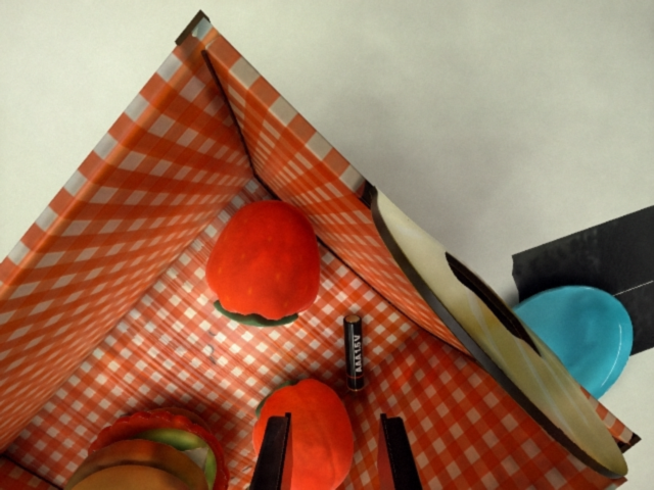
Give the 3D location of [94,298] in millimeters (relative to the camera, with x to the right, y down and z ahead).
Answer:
(-82, 19, 116)

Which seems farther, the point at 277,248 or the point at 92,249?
the point at 277,248

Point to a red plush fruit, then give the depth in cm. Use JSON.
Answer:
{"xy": [263, 249], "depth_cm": 12.2}

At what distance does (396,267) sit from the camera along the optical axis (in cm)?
10.7

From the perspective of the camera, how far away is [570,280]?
0.201 metres

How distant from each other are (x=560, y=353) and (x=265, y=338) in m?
0.189

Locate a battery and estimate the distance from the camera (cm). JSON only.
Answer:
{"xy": [353, 381], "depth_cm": 18.4}

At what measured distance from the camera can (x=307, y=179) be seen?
3.66 inches

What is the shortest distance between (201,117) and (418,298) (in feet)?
0.307

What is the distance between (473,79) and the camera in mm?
165

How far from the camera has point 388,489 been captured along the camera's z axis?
0.283 feet

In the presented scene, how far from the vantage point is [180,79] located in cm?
6.7

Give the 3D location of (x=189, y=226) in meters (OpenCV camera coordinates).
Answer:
(-0.059, -0.008, 0.139)

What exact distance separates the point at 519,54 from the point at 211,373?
0.235m

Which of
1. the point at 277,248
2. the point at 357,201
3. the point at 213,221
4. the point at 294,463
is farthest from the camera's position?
the point at 213,221

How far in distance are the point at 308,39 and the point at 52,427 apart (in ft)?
0.811

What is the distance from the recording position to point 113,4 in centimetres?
14.3

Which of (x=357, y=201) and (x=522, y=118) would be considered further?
(x=522, y=118)

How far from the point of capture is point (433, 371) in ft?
0.555
